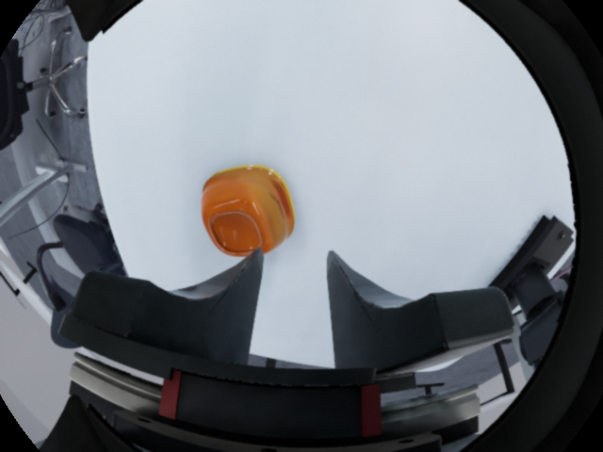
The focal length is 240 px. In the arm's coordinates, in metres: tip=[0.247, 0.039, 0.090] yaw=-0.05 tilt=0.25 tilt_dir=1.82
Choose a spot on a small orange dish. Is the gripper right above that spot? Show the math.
Small orange dish: pixel (252, 197)
Going straight down, the gripper lands at: (307, 177)
Gap right in the image ≈ -0.043 m
Gap up in the image ≈ -0.003 m
Image right, in the arm's axes = (cos(yaw), sin(yaw)) = (cos(-0.05), sin(-0.05)) = (0.999, -0.050)
Image up, in the arm's axes = (-sin(yaw), cos(yaw)) = (0.050, 0.999)
Move = gap right × image right + gap up × image up = -0.043 × (0.999, -0.050) + (-0.003) × (0.050, 0.999) = (-0.043, -0.001) m
Target = tip + move = (0.247, 0.039) + (-0.043, -0.001) = (0.204, 0.038) m
Length of the move = √((-0.043)² + (-0.001)²) = 0.043 m
Lined up (within 0.02 m)? 0.043 ≥ 0.02, so no
